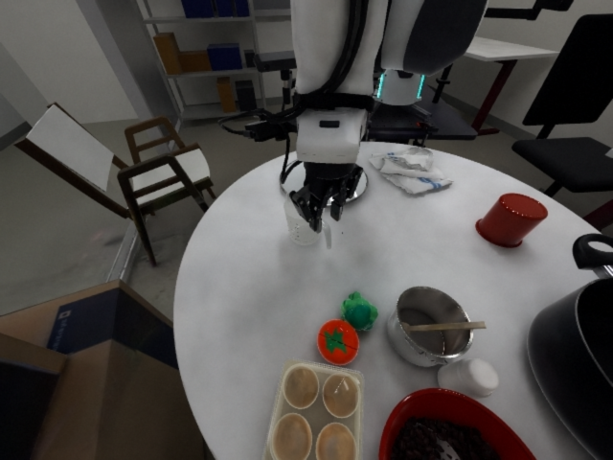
Has the white tea towel at (x=422, y=157) got more than 1 m of space between it and the camera?

No.

What distance is the wooden chair at (x=46, y=135) from the camera at?

Around 0.893 m.

In this picture, how far from the camera is the swivel chair at (x=573, y=169)?

Around 1.127 m.

Please identify which of the red bowl at (x=457, y=402) and the red mug at (x=505, y=231) is nearest the camera.

The red bowl.

Is point (x=478, y=414) farther from the camera than point (x=259, y=232), or is it the other way around?

Point (x=259, y=232).

Which one's further back, point (x=497, y=265) or point (x=234, y=170)?

Point (x=234, y=170).

For this image, determine the depth of point (x=331, y=50).

Around 0.195 m.

